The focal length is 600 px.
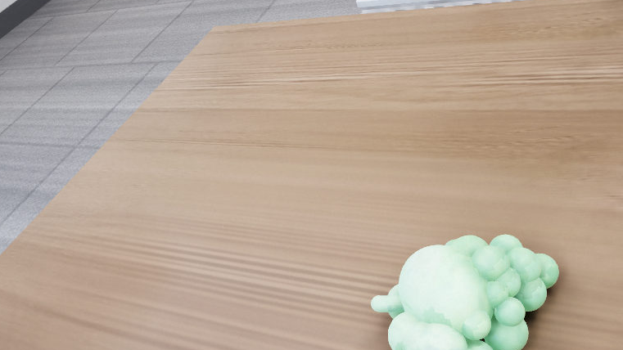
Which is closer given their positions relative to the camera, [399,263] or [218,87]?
[399,263]

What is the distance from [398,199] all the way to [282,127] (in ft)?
0.41

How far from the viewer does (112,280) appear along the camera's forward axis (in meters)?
0.36

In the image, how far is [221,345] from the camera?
0.974 feet

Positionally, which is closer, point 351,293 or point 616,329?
point 616,329

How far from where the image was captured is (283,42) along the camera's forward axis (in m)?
0.52

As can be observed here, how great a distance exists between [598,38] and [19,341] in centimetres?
39.5

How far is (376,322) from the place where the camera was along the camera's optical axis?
0.901 feet

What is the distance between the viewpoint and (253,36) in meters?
0.55

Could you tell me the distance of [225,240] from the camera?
13.94 inches

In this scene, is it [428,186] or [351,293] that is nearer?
[351,293]

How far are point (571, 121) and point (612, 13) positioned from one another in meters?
0.11

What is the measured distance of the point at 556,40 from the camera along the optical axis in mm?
387

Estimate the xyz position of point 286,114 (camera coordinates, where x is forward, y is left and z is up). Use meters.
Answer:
(0.433, 0.018, 0.043)

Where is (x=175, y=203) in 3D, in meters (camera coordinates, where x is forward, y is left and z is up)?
(0.399, 0.089, -0.019)

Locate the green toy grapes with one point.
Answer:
(495, 284)

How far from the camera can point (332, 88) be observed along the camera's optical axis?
43.7 cm

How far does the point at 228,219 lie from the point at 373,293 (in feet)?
0.39
